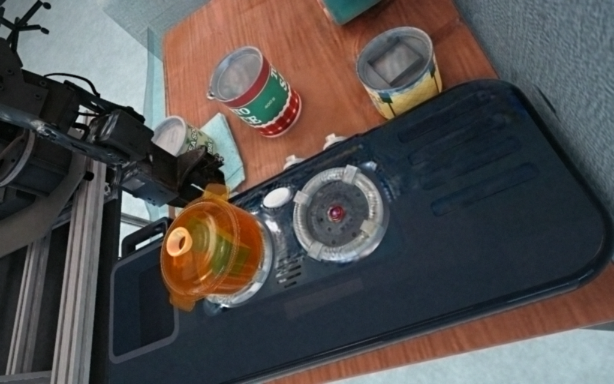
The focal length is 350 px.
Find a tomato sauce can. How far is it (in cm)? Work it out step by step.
Pixel: (266, 99)
Endpoints: (247, 123), (286, 81)
Size in the image = sqrt((286 - 247)^2 + (123 - 81)^2) = 57 px
Physical size: about 6.4 cm
Depth = focal length * physical size / size in the image = 350 * 6.4 / 57 = 39.3 cm
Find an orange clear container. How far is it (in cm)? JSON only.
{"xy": [246, 255], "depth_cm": 29.5}
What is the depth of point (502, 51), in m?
0.311
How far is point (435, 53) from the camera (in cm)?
35.8
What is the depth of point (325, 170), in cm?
31.8
